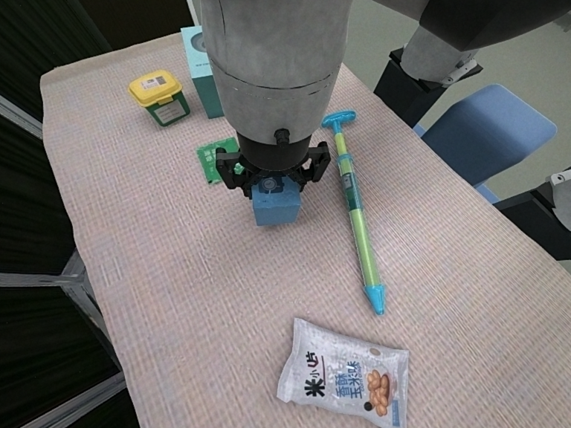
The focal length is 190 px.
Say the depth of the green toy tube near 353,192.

365 mm

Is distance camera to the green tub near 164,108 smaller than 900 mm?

Yes

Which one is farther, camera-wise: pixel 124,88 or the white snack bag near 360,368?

Pixel 124,88

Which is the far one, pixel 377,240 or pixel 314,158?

Pixel 377,240

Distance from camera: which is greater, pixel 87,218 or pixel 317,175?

Pixel 87,218

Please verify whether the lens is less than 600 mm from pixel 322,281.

Yes

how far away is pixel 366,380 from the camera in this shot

263 mm

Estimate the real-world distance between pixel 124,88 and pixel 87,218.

346 mm

